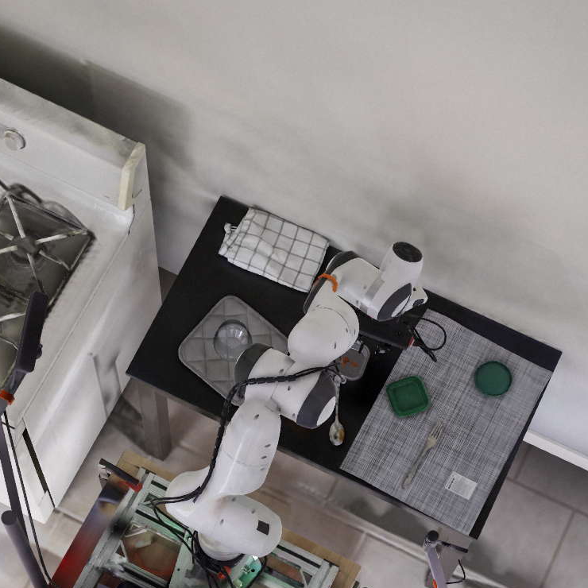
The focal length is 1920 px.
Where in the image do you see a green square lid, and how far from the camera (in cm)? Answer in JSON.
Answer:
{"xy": [400, 395], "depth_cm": 448.3}

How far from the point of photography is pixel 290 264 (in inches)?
180.15

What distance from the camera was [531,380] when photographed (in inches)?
177.46

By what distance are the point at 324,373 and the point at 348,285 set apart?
34.2 cm

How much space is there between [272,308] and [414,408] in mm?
412

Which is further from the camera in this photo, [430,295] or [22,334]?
[430,295]

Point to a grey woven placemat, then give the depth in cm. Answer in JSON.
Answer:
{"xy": [450, 479], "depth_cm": 442.0}

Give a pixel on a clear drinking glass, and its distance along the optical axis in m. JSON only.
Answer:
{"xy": [226, 343], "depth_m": 4.500}

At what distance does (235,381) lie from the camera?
3871mm

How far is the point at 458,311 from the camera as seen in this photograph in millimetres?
4562

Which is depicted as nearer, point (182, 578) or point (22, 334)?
point (22, 334)

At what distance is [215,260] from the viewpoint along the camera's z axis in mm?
4589

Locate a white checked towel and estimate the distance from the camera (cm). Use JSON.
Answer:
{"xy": [287, 261], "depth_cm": 457.5}

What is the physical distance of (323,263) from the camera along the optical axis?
15.072ft

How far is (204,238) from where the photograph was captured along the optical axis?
460.7 centimetres

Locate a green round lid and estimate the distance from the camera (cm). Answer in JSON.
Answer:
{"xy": [492, 382], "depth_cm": 450.1}

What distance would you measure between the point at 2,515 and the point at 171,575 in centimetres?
78.4

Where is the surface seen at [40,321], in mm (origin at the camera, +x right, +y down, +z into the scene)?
(-521, 56, 3937)

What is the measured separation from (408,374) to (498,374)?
0.213 meters

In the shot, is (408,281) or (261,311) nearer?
(408,281)

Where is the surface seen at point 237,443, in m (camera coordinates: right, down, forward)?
(-0.112, 0.298, 3.825)

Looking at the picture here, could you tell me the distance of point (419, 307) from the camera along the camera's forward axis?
4564mm
